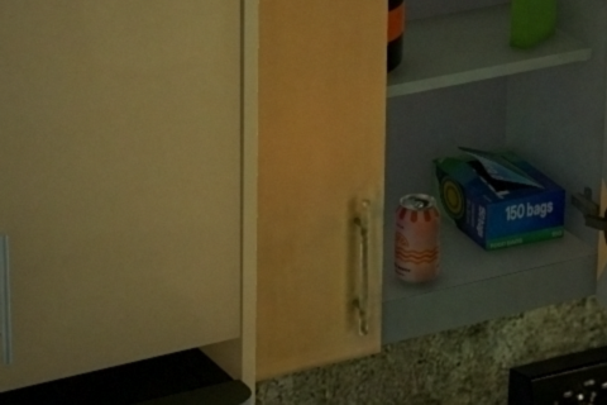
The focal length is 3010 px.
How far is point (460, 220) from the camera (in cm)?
458.0
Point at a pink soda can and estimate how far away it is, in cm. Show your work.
Location: (411, 241)
Endpoints: (417, 193), (417, 283)
Span in the image = 283 − 193 = 90 px
Real span ≈ 13.1 cm
Depth = focal length × real span / span in the image = 3010 × 13.1 / 90 = 438.1 cm
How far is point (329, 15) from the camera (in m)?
4.10
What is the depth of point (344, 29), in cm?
412.4
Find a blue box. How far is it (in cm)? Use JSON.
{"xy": [491, 214], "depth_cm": 449.6}
